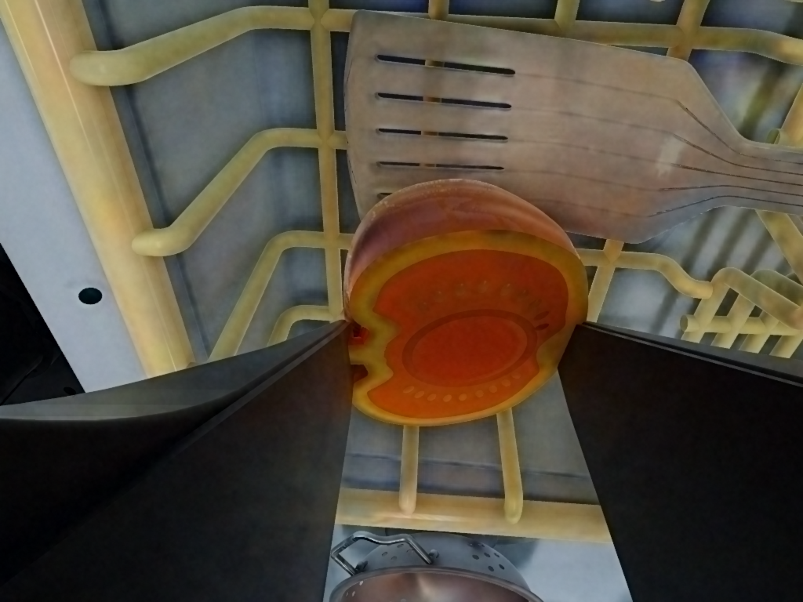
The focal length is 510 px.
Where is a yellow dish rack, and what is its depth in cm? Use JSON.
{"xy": [143, 299], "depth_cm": 8.5}
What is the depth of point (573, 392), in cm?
9.6
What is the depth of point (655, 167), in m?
0.09
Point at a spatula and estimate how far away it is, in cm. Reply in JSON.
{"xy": [587, 146], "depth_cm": 9.8}
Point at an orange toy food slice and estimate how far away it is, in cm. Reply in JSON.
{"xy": [482, 291], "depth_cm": 8.5}
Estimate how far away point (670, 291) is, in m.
0.15
